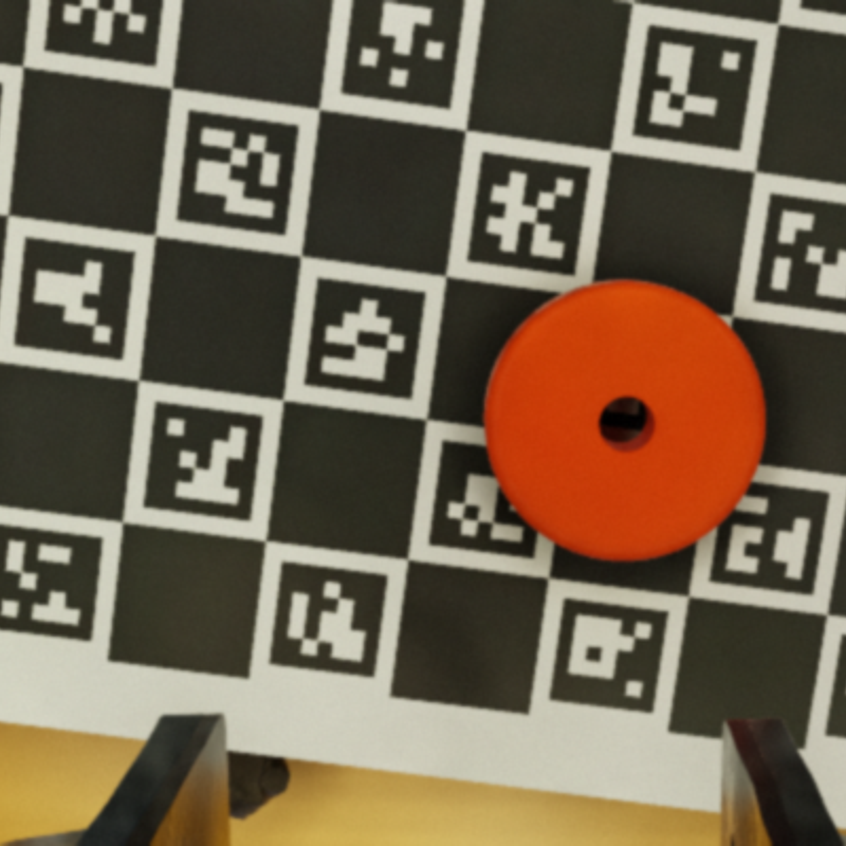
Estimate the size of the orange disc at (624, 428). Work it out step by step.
Physical size ≈ 3.8 cm
Opposite edges: (624, 279), (624, 560)
Size in the image = 560 − 279 = 281 px
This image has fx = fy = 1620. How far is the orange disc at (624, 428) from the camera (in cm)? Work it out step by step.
Depth = focal length × physical size ÷ size in the image = 1620 × 3.8 ÷ 281 = 21.9 cm
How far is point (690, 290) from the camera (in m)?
0.225
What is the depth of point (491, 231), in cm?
22.3
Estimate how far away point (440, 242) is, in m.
0.223
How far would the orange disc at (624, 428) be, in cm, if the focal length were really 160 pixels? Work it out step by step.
Depth = focal length × physical size ÷ size in the image = 160 × 3.8 ÷ 281 = 2.2 cm
